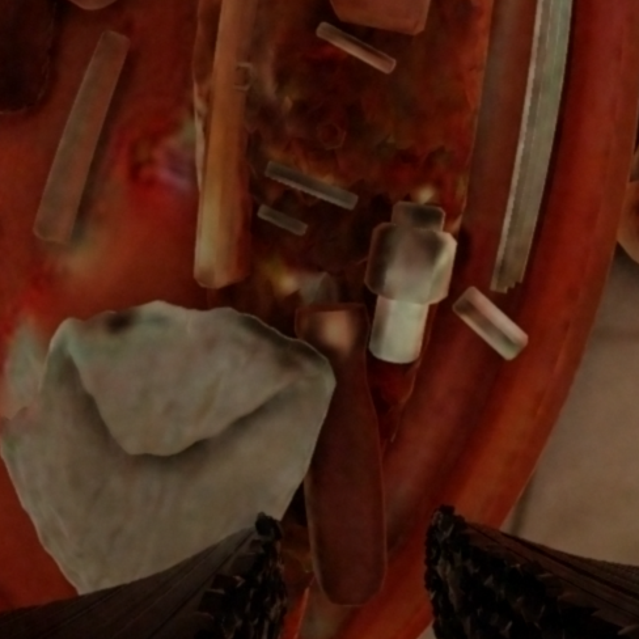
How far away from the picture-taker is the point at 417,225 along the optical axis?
10.8 cm

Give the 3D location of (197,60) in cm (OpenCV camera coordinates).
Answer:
(-3.2, -6.5, 12.0)

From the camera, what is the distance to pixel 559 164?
125 mm

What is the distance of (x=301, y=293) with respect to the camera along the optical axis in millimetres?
132

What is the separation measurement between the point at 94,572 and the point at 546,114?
0.533 feet

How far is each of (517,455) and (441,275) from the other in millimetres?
45

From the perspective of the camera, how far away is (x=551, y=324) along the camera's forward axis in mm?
113

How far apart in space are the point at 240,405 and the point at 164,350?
2.1cm

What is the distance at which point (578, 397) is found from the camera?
144 mm

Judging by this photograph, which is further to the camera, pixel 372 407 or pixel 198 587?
pixel 372 407

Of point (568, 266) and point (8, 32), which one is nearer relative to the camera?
point (568, 266)

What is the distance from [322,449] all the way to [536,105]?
0.092 m

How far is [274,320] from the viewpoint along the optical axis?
13.6cm

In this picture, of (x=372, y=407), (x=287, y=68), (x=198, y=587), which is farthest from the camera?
(x=372, y=407)

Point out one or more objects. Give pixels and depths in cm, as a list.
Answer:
- dark red tool handle (348, 519): 12.4 cm
- small pipe fitting (411, 255): 10.7 cm

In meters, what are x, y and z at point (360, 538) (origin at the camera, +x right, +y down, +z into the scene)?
(0.010, 0.056, 0.125)

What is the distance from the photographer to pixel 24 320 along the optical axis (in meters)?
0.170

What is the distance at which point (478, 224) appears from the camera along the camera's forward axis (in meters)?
0.136
